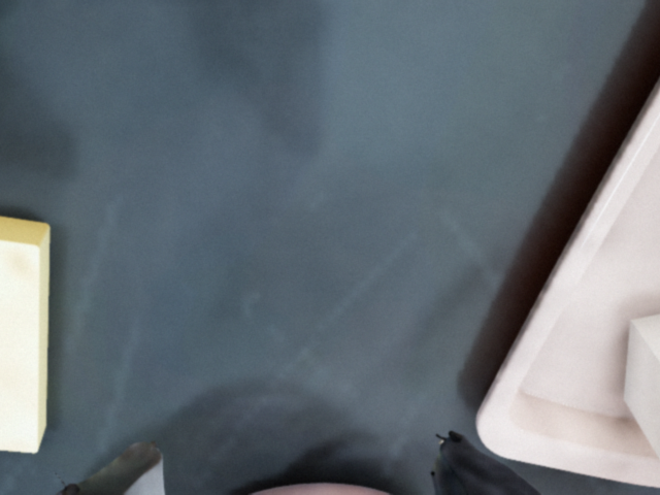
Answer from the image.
The yellow block at (9, 312) appears at a camera distance of 16.0 cm.
The spot at (30, 118) sits 14.2 cm from the camera.
The straight-line distance between the yellow block at (9, 312) and the spot at (193, 457) is 8.1 cm.
